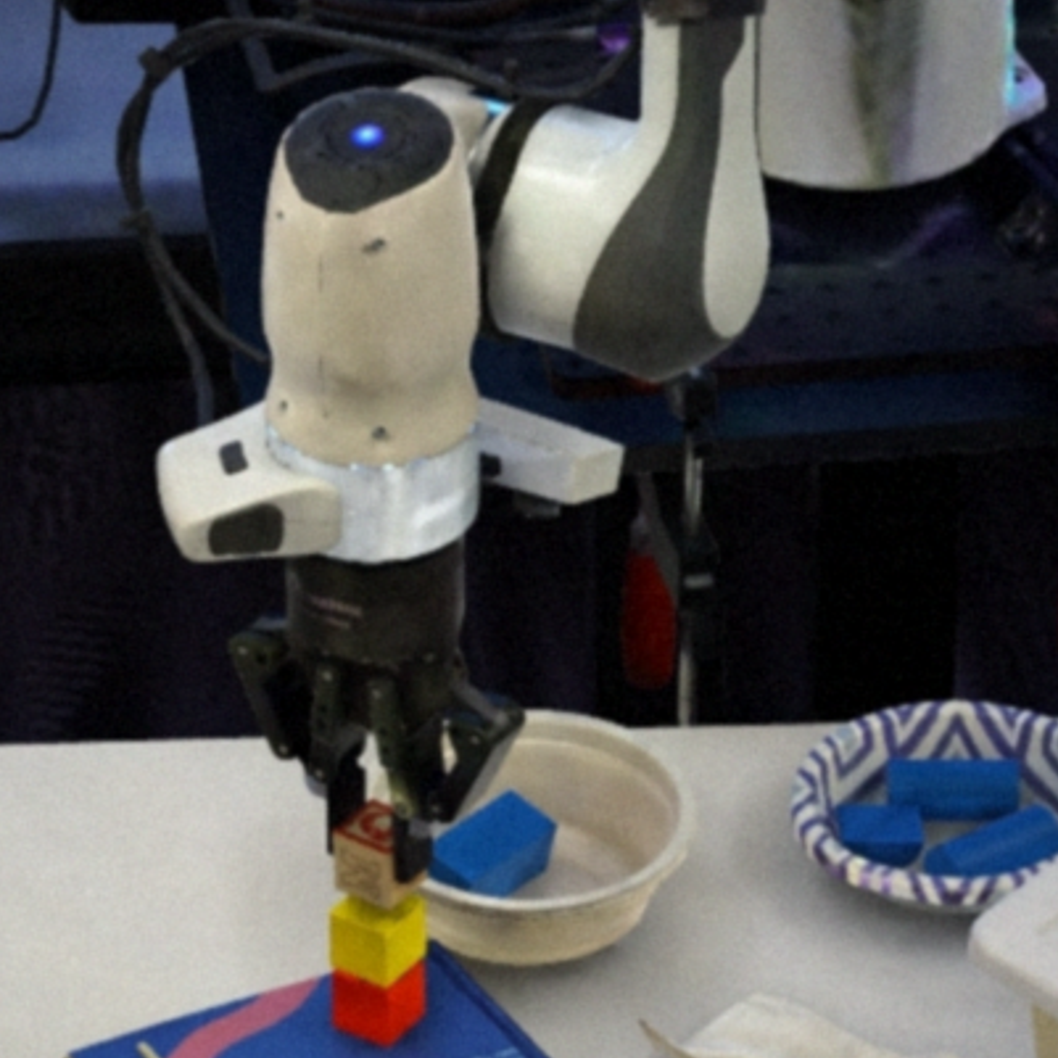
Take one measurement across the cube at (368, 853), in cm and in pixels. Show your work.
Real span ~ 4.1 cm
Edges: (343, 823), (405, 896)
Span in the image = sqrt((405 - 343)**2 + (896 - 823)**2) = 96 px
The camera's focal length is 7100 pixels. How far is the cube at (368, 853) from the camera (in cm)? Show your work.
Distance from the camera = focal length * real span / span in the image = 7100 * 4.1 / 96 = 303.2 cm
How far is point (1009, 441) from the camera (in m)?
3.286
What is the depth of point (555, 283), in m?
2.871
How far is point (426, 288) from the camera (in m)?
2.823
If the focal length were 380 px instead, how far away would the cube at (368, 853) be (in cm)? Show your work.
Distance from the camera = focal length * real span / span in the image = 380 * 4.1 / 96 = 16.2 cm
